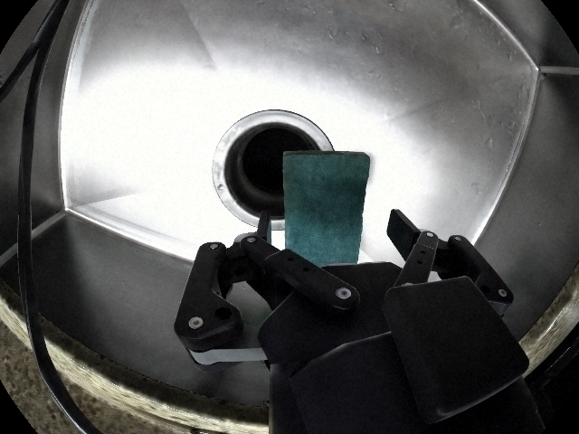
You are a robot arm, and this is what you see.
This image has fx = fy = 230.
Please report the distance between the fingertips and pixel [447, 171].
approximately 14.0 cm
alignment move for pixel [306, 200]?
1.6 cm to the left, 0.2 cm up
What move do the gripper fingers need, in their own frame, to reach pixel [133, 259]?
19.2 cm to the left, 5.3 cm down, 0.6 cm forward
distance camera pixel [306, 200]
approximately 19.0 cm
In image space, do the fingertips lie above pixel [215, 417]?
yes
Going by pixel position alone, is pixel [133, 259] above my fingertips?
no
